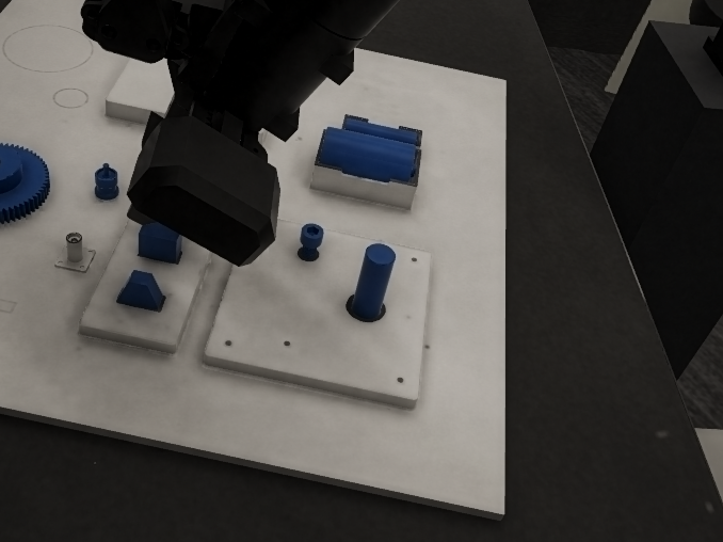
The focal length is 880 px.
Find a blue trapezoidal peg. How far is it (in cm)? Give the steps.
Location: (140, 296)
Edges: (123, 285), (161, 293)
Span in the image = sqrt((161 - 123)^2 + (293 - 285)^2) = 39 px
Real span: about 2.1 cm
Distance = focal length * real span / span in the image = 880 * 2.1 / 39 = 47.4 cm
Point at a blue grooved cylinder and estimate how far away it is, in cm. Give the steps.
Location: (103, 188)
Edges: (107, 163), (107, 200)
Span in the image = 200 - 163 = 37 px
Real span: about 2.3 cm
Distance = focal length * real span / span in the image = 880 * 2.3 / 37 = 54.7 cm
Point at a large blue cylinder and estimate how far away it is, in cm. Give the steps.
Location: (338, 149)
Edges: (322, 147), (415, 167)
Span in the image = sqrt((415 - 322)^2 + (167 - 147)^2) = 95 px
Real span: about 6.2 cm
Distance = focal length * real span / span in the image = 880 * 6.2 / 95 = 57.4 cm
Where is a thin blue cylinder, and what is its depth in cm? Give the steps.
Location: (376, 131)
Edges: (345, 123), (416, 139)
Span in the image = sqrt((416 - 345)^2 + (139 - 123)^2) = 73 px
Real span: about 4.9 cm
Distance = focal length * real span / span in the image = 880 * 4.9 / 73 = 59.1 cm
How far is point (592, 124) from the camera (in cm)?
204.9
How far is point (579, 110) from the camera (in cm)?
208.4
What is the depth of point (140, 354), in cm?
44.7
